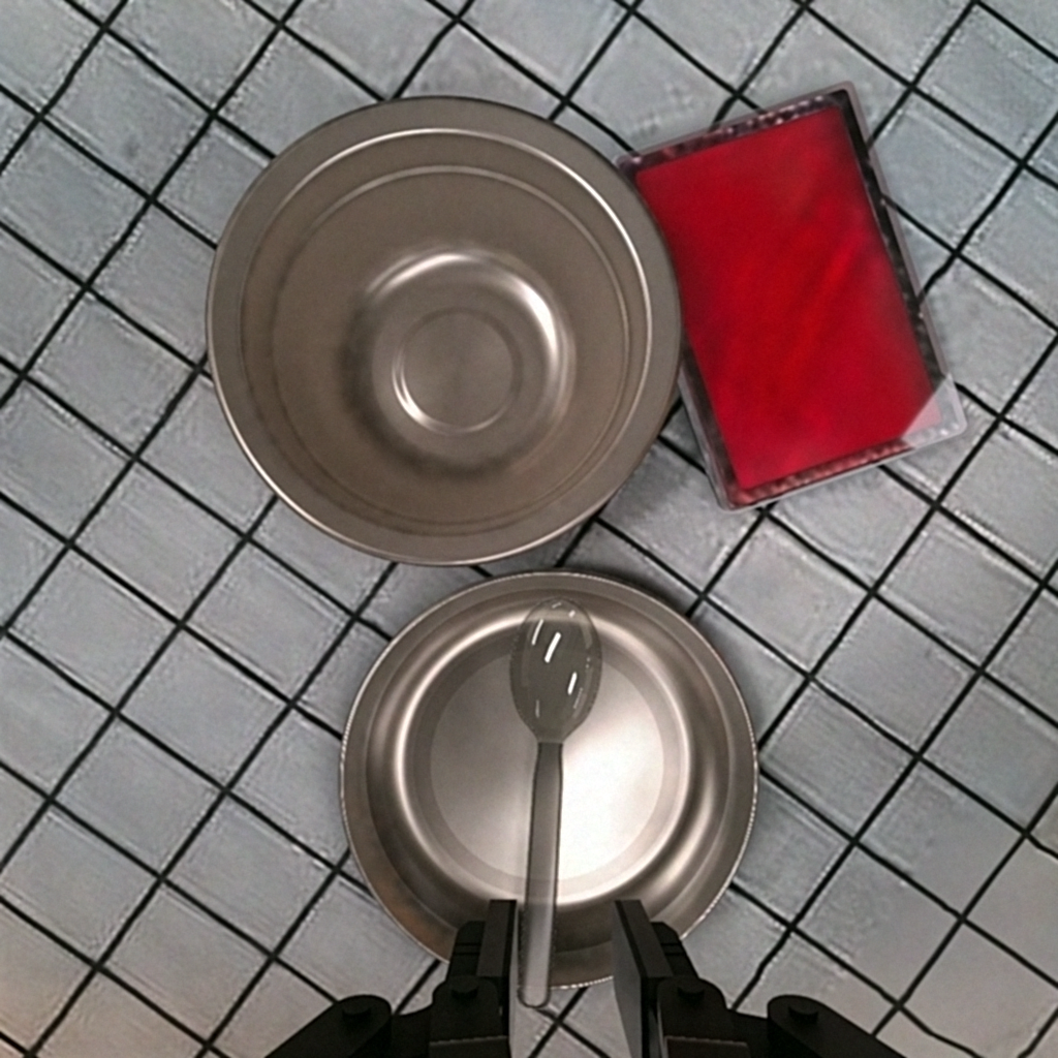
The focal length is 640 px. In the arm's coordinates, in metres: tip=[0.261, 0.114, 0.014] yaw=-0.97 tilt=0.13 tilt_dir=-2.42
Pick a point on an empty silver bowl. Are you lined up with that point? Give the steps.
Empty silver bowl: at (426, 289)
Spot straight below the gripper: (552, 833)
Error right in the picture ≈ -0.043 m
Error up in the picture ≈ 0.185 m
Picture right, in the arm's axes = (cos(yaw), sin(yaw)) = (cos(-0.97), sin(-0.97)) = (0.565, -0.825)
Picture up, in the arm's axes = (-sin(yaw), cos(yaw)) = (0.825, 0.565)
Move = error right × picture right + error up × picture up = -0.043 × (0.565, -0.825) + 0.185 × (0.825, 0.565) = (0.128, 0.140) m
Goal = tip + move = (0.261, 0.114) + (0.128, 0.140) = (0.389, 0.254) m
Length of the move = √(0.128² + 0.140²) = 0.190 m
Lined up (within 0.02 m)? 0.190 ≥ 0.02, so no
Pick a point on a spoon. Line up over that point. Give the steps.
Spoon: at (555, 677)
Spot straight below the gripper: (552, 833)
Error right in the picture ≈ 0.001 m
Error up in the picture ≈ 0.050 m
Picture right, in the arm's axes = (cos(yaw), sin(yaw)) = (cos(-0.97), sin(-0.97)) = (0.565, -0.825)
Picture up, in the arm's axes = (-sin(yaw), cos(yaw)) = (0.825, 0.565)
Move = error right × picture right + error up × picture up = 0.001 × (0.565, -0.825) + 0.050 × (0.825, 0.565) = (0.042, 0.027) m
Goal = tip + move = (0.261, 0.114) + (0.042, 0.027) = (0.303, 0.141) m
Length of the move = √(0.042² + 0.027²) = 0.050 m
Already lined up (within 0.02 m)? 0.050 ≥ 0.02, so no
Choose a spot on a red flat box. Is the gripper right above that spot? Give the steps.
Red flat box: at (801, 263)
Spot straight below the gripper: (552, 833)
Error right in the picture ≈ 0.083 m
Error up in the picture ≈ 0.189 m
Picture right, in the arm's axes = (cos(yaw), sin(yaw)) = (cos(-0.97), sin(-0.97)) = (0.565, -0.825)
Picture up, in the arm's axes = (-sin(yaw), cos(yaw)) = (0.825, 0.565)
Move = error right × picture right + error up × picture up = 0.083 × (0.565, -0.825) + 0.189 × (0.825, 0.565) = (0.203, 0.038) m
Goal = tip + move = (0.261, 0.114) + (0.203, 0.038) = (0.464, 0.152) m
Length of the move = √(0.203² + 0.038²) = 0.207 m
Lined up (within 0.02 m)? 0.207 ≥ 0.02, so no
